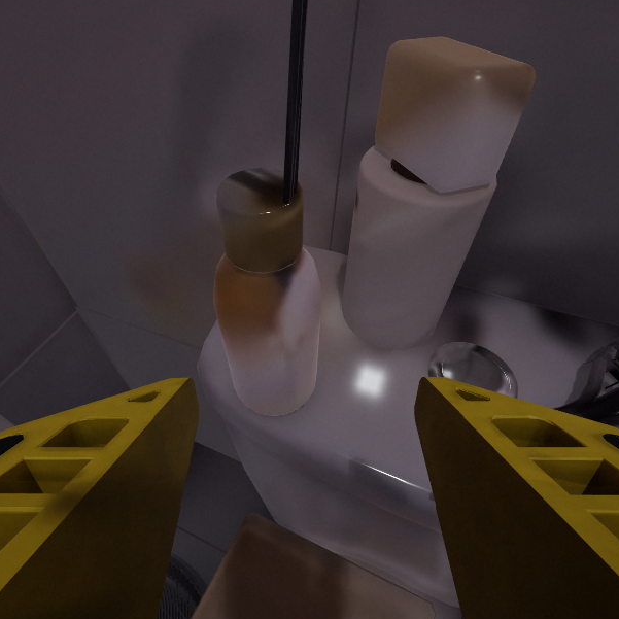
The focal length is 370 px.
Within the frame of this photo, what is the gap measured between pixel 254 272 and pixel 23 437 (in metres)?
0.090

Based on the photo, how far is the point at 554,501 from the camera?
0.050 meters

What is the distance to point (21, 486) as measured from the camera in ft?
0.186

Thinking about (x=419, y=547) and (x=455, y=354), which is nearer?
(x=455, y=354)

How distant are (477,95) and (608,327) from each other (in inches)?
8.56

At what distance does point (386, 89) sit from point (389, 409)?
0.561 ft

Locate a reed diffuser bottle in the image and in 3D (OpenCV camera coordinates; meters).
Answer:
[274,265], at (-0.013, -0.017, 0.138)

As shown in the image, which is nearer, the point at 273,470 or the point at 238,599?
the point at 273,470

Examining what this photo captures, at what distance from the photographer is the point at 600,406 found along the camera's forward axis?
0.673 ft

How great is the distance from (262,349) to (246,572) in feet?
1.291

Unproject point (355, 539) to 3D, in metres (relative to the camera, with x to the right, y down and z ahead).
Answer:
(0.040, 0.200, 0.337)

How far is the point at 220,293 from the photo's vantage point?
0.152 m

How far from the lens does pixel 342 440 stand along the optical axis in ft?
0.682

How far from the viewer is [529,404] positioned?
0.076 meters

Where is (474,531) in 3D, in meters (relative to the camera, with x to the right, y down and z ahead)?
(0.029, 0.039, 0.069)

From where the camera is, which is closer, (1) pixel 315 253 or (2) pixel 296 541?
(1) pixel 315 253

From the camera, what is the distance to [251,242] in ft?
0.423

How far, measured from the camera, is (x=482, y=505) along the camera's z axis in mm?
66
